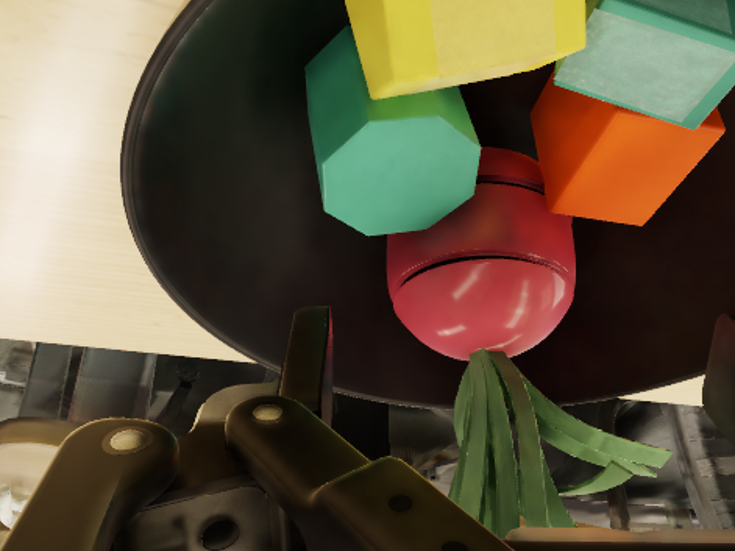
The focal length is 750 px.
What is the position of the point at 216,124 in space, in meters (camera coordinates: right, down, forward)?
(-0.036, -0.036, 0.180)

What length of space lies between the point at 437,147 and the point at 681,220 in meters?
0.090

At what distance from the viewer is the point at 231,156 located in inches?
7.53

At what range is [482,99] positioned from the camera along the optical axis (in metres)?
0.209

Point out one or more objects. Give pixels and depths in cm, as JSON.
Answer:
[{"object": "red toy vegetable", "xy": [492, 490], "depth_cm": 19.2}, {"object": "green octagonal prism block", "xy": [425, 169], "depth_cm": 17.5}, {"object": "orange block", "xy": [642, 161], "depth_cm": 17.6}]

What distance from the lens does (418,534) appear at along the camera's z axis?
0.252ft

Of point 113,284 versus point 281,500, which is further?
point 113,284

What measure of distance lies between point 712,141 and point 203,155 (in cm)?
11.8

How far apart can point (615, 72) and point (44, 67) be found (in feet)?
0.485

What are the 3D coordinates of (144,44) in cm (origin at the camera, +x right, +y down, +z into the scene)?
(-5.9, -6.1, 19.8)

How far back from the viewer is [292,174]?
8.37 inches

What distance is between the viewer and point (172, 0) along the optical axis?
187 millimetres

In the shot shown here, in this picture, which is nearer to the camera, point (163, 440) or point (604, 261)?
point (163, 440)

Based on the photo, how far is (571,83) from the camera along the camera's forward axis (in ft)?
0.527

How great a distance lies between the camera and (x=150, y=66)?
121 mm

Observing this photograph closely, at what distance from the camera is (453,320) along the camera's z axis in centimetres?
18.9

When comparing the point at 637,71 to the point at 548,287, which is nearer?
the point at 637,71

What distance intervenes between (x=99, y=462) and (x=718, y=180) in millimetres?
181
